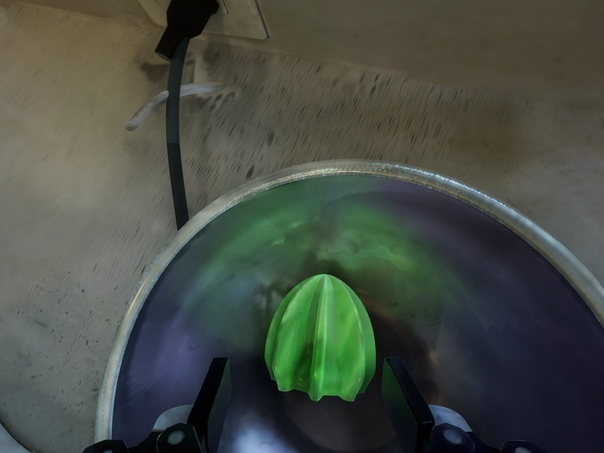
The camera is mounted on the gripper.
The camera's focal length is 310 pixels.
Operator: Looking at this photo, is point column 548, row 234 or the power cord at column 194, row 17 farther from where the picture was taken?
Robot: the power cord at column 194, row 17
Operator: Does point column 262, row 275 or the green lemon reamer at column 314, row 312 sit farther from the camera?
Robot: point column 262, row 275
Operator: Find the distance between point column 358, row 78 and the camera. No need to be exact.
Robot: 9 inches
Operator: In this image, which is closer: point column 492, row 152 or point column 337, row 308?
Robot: point column 337, row 308
